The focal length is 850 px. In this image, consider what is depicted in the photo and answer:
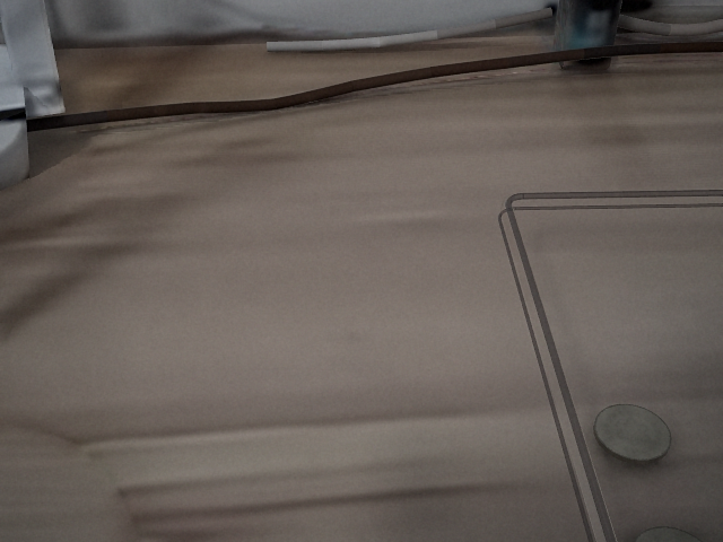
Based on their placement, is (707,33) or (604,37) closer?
(604,37)

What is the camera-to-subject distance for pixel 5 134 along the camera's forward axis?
400mm

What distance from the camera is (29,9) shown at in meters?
0.42

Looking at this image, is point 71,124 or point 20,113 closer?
point 20,113

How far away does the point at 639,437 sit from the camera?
0.28 meters

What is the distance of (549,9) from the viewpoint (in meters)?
0.53

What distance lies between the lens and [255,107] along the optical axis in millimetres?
476

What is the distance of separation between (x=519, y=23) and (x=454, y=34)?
0.04 metres

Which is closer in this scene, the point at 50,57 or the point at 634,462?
the point at 634,462

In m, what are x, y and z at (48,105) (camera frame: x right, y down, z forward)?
(-0.160, -0.085, 0.434)

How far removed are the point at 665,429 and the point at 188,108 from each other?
30.1 centimetres

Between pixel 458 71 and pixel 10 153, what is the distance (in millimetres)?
247

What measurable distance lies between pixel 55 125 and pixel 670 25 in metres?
0.38

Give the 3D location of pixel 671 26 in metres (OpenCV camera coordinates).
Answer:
(0.199, -0.157, 0.545)

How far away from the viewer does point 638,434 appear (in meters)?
0.28

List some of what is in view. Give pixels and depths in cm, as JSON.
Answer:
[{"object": "silver coin", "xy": [644, 446], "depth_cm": 27.8}, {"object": "dark brown strip", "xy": [73, 119], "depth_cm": 44.4}]

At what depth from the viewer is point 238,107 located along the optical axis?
0.47 meters

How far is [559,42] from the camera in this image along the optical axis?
52.6 centimetres
